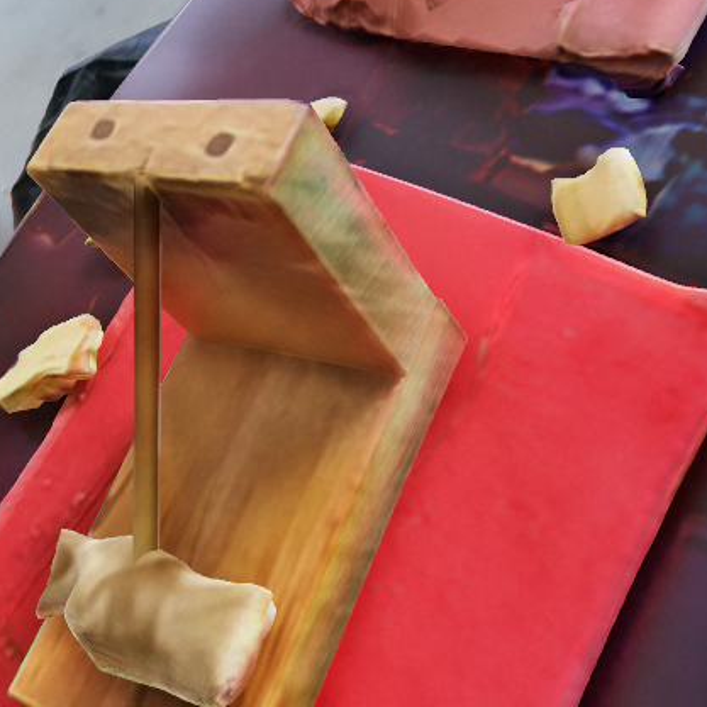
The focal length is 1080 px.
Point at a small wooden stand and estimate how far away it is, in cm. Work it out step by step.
Location: (270, 475)
Opposite edges: (222, 100), (319, 693)
Span in pixels = sqrt((319 - 222)^2 + (693 - 100)^2) = 601 px
Actual span ≈ 11.3 cm
Distance = focal length * actual span / span in pixels = 1080 * 11.3 / 601 = 20.3 cm
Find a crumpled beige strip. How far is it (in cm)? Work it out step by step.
Location: (165, 646)
Opposite edges: (127, 679), (174, 558)
Span in pixels = sqrt((174 - 127)^2 + (679 - 558)^2) = 130 px
Actual span ≈ 2.3 cm
Distance = focal length * actual span / span in pixels = 1080 * 2.3 / 130 = 19.1 cm
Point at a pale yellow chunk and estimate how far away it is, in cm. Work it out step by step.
Location: (611, 200)
Opposite edges: (554, 216), (641, 178)
Span in pixels = sqrt((641 - 554)^2 + (216 - 178)^2) = 95 px
Actual span ≈ 2.1 cm
Distance = focal length * actual span / span in pixels = 1080 * 2.1 / 95 = 23.9 cm
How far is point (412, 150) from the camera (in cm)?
29.1
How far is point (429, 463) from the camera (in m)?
0.228
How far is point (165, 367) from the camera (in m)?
0.273
